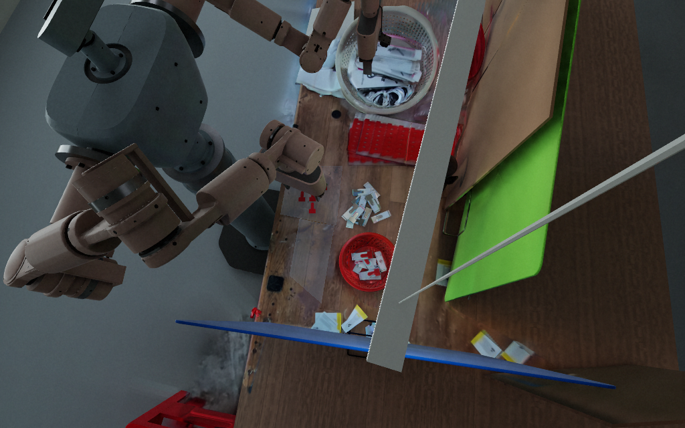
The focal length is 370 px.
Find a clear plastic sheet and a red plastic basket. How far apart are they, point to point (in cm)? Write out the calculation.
Clear plastic sheet: pixel (315, 247), depth ≈ 115.2 cm
Red plastic basket: pixel (362, 286), depth ≈ 106.2 cm
Gap across the image ≈ 17.8 cm
Depth gap = 115.2 - 106.2 = 9.0 cm
Distance = √(gap across the image² + depth gap²) = √(17.8² + 9.0²) = 19.9 cm
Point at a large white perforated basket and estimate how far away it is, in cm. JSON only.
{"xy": [351, 29], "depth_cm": 121.1}
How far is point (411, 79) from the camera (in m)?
1.22
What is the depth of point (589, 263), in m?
1.11
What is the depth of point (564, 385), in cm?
79.2
